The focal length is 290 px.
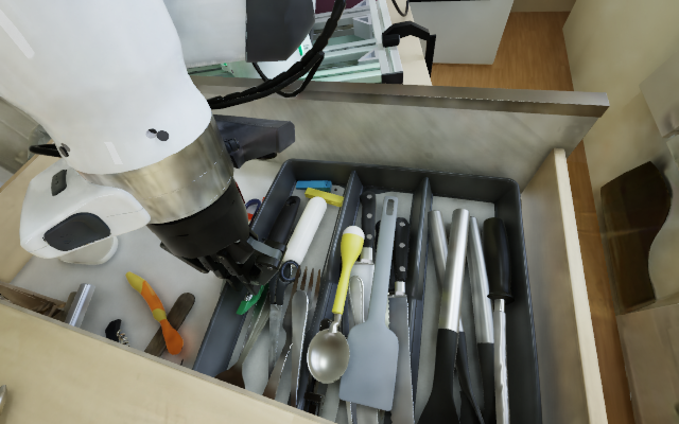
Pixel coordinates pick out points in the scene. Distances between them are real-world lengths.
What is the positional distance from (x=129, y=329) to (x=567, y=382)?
504 millimetres

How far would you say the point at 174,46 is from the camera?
148 millimetres

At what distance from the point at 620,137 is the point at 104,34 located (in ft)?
4.855

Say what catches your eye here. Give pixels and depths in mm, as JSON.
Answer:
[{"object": "kitchen utensil", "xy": [479, 292], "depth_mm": 327}, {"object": "yellow handled utensil", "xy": [332, 365], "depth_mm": 310}, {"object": "yellow clip", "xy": [327, 196], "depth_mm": 440}, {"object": "grey spatula", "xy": [358, 378], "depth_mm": 298}, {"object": "kitchen knife", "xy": [401, 398], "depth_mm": 289}, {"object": "sharpening steel", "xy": [497, 234], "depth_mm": 352}]

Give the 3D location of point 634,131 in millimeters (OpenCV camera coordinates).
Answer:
(1013, -275, 980)

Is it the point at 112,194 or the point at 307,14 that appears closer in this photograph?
the point at 112,194

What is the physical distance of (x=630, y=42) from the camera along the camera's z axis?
1.083 metres

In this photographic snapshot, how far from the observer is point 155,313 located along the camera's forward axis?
0.386 meters

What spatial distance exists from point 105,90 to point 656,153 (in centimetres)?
131.3

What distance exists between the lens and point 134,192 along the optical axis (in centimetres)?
16.6

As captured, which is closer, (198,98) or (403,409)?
(198,98)

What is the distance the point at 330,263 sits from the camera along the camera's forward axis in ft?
1.194

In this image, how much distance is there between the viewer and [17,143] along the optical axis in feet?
4.451

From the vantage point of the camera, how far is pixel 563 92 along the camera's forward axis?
298mm

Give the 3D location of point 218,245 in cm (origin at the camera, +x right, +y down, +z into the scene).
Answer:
(-9.9, 2.7, 23.3)

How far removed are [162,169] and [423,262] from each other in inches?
11.95

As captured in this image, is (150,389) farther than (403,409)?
No

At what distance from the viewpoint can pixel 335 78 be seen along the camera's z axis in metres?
0.510
